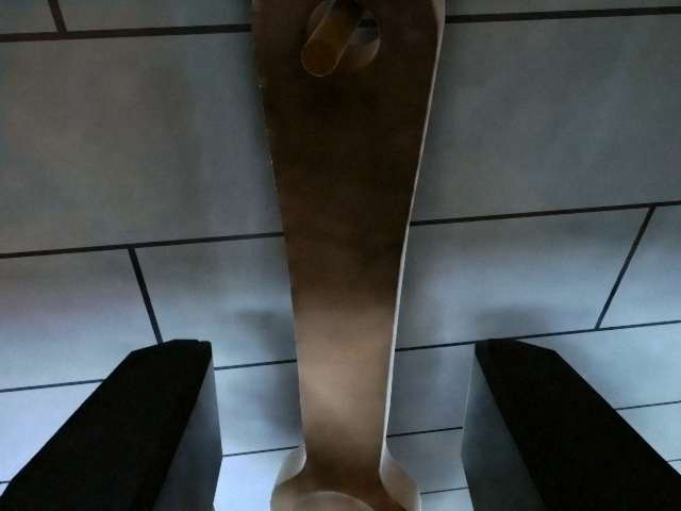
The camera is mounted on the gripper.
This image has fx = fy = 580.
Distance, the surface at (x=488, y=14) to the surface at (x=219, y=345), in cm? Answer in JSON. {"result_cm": 8.1}
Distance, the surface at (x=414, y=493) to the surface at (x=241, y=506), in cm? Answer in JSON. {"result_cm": 6.8}
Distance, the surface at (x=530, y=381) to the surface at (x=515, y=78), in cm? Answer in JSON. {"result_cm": 4.6}
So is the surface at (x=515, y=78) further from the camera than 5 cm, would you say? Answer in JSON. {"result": true}
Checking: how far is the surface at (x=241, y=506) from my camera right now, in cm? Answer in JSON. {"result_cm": 17.2}
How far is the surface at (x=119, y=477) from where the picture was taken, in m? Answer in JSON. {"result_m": 0.063}
